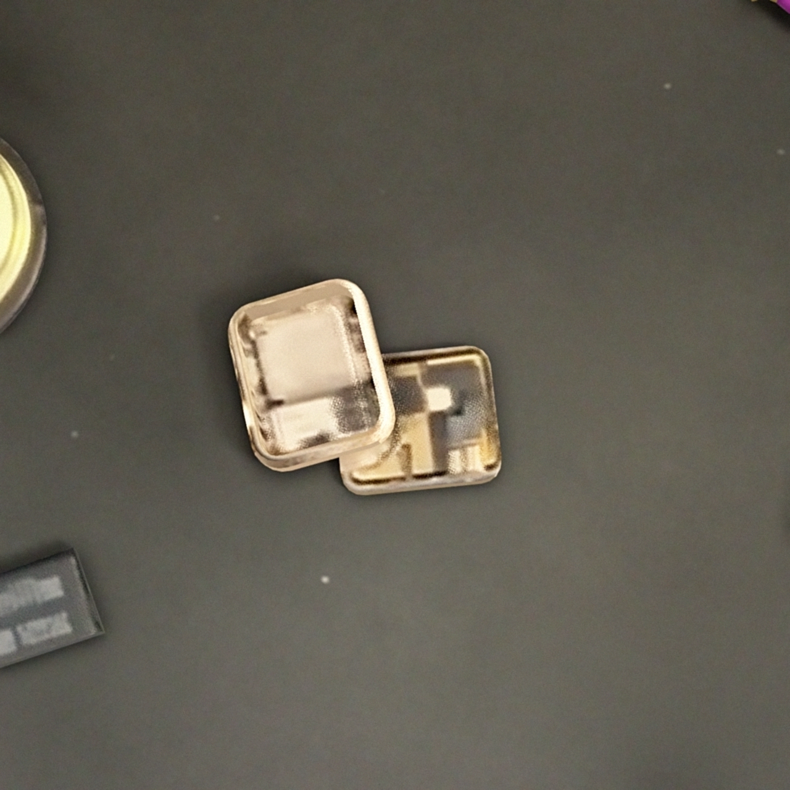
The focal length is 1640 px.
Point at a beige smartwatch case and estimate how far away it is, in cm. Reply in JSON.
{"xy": [318, 351], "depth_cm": 37.5}
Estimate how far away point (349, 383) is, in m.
0.372
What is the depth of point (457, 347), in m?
0.378
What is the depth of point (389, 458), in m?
0.371
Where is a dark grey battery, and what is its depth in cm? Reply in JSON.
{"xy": [48, 613], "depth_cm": 36.1}
